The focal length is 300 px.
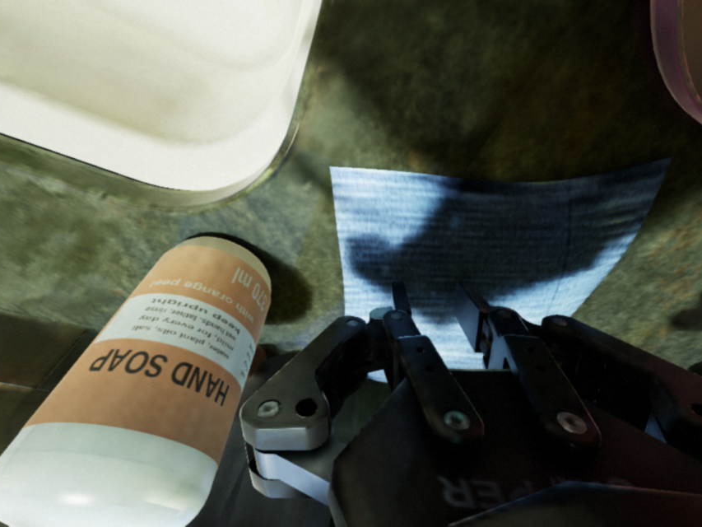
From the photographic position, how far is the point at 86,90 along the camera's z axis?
7.04 inches

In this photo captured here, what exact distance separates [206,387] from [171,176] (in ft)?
0.417

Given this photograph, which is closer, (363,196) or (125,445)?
(125,445)

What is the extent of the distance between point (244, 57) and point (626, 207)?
1.030 feet

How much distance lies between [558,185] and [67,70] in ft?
0.934

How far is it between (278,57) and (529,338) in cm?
29.2

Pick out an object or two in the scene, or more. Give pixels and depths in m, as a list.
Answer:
- hand soap bottle (113, 456): 0.089 m

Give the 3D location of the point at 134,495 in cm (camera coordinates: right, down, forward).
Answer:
(-6.3, 6.8, 8.8)

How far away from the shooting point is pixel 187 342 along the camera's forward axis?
0.395 ft

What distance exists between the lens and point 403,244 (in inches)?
6.53

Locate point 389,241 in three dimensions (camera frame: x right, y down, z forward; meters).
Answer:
(0.022, -0.012, 0.165)

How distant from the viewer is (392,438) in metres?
0.071

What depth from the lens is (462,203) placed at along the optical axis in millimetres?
149

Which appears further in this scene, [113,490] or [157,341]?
[157,341]

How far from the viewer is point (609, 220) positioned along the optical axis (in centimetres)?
15.0

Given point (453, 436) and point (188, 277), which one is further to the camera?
point (188, 277)

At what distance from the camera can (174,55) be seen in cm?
23.8

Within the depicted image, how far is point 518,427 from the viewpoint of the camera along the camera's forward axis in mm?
72
